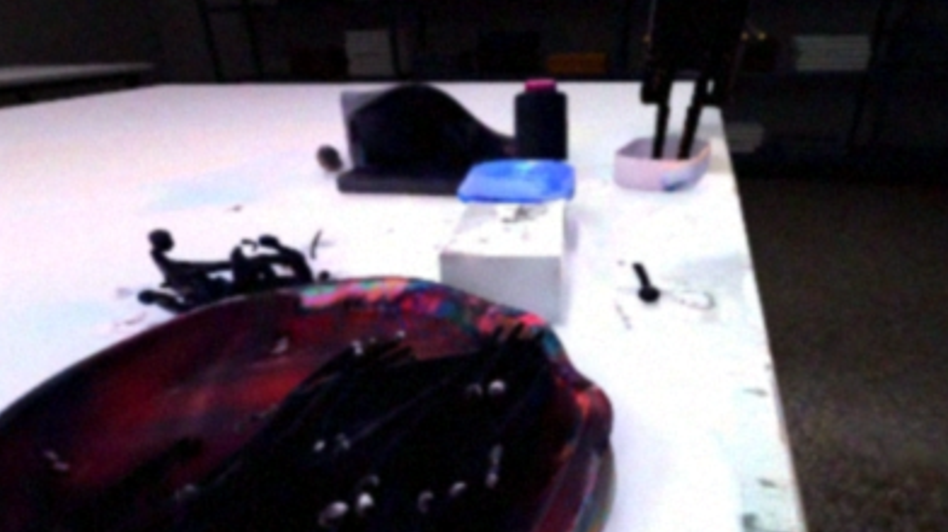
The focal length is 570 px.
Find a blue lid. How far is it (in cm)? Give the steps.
Position in the image: (540, 184)
Edge pixels: (461, 181), (575, 181)
Size in pixels = 575 - 461 = 114 px
Physical size: about 9.7 cm
Depth = focal length * physical size / size in pixels = 570 * 9.7 / 114 = 48.5 cm
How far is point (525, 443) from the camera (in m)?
0.24
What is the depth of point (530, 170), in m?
0.53
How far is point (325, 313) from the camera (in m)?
0.35
